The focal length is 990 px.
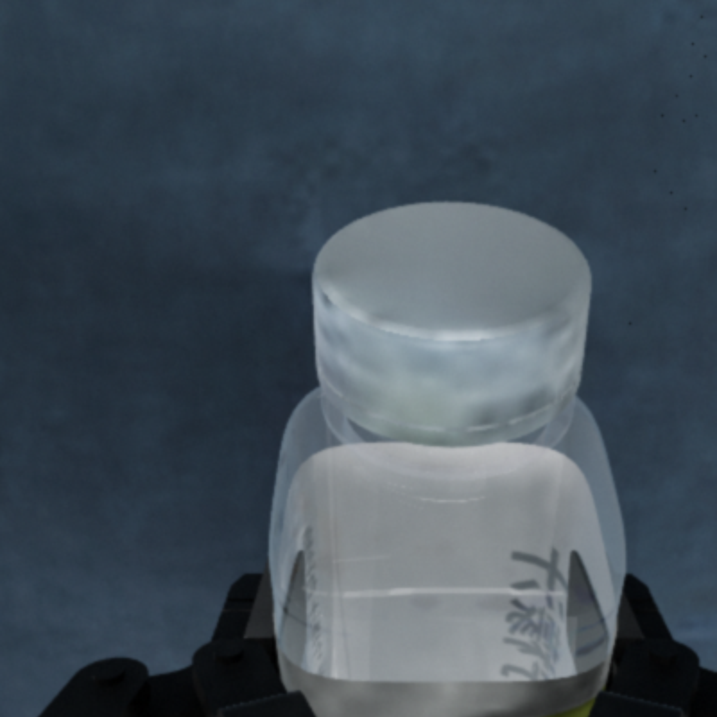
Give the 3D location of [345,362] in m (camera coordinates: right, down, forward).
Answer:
(-0.002, 0.001, 0.137)

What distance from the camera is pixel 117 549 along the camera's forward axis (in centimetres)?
36.0

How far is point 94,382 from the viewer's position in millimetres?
331

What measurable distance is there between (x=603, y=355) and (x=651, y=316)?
2.0 cm

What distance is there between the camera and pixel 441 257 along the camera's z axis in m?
0.14

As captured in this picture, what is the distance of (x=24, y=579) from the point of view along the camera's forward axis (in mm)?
368

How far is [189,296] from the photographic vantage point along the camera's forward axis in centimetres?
31.5

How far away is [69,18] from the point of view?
282 millimetres

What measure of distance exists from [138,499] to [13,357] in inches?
2.53

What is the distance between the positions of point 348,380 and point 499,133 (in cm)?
16.9

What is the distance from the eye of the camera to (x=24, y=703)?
1.298ft

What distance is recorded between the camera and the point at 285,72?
284mm

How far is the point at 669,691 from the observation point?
0.492 ft

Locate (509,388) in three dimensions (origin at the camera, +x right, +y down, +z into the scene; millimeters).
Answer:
(20, 4, 132)

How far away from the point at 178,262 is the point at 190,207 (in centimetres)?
1.8

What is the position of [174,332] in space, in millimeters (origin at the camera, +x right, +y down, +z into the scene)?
(-58, -8, 321)
